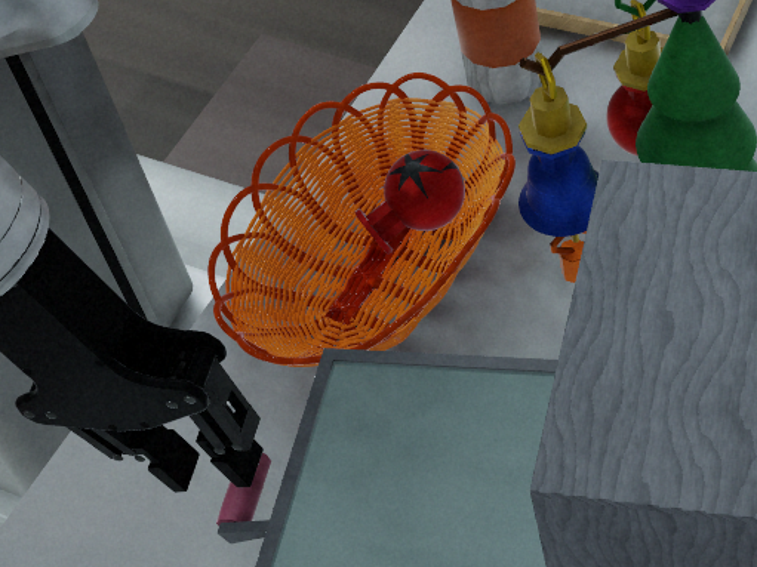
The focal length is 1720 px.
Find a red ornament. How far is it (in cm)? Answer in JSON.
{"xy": [436, 200], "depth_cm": 82.9}
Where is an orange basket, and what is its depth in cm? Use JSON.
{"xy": [294, 353], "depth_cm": 80.9}
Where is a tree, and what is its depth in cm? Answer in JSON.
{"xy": [691, 119], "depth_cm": 72.9}
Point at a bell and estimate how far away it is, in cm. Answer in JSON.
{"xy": [548, 188], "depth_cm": 74.4}
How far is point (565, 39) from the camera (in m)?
0.93
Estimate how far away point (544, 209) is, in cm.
75.4
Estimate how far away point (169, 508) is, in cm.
78.6
